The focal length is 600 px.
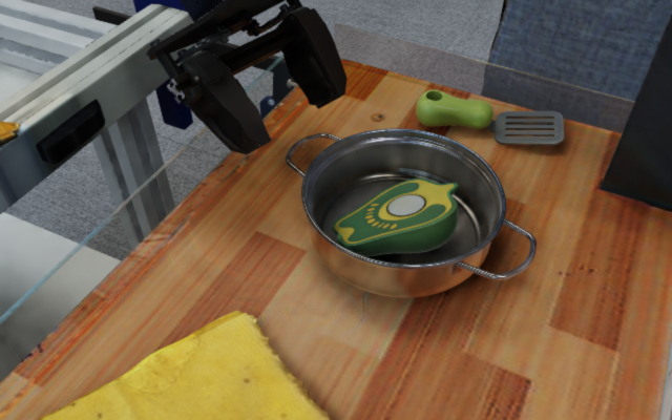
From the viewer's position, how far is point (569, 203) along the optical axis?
33.3 cm

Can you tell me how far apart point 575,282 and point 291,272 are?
0.14 m

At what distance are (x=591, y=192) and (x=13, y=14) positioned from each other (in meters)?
0.48

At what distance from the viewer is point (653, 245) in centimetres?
31.0

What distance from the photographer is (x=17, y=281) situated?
0.73 m

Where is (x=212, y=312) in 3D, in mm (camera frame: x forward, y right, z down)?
(282, -58, 48)

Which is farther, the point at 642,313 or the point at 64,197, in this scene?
the point at 64,197

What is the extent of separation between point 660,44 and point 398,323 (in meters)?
0.17

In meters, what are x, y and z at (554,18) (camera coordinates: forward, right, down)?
(0.389, 0.141, -0.124)

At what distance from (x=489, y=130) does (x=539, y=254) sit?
3.99 inches

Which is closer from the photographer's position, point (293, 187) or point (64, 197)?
point (293, 187)

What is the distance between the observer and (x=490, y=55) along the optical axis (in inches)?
16.70

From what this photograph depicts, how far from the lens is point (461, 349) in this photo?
0.27 meters

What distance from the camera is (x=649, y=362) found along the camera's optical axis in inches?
10.29

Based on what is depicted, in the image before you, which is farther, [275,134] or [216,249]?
[275,134]

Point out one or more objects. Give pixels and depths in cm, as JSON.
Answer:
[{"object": "spatula", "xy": [471, 116], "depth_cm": 37.0}]

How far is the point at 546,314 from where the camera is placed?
0.28 m

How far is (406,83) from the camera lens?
1.376ft
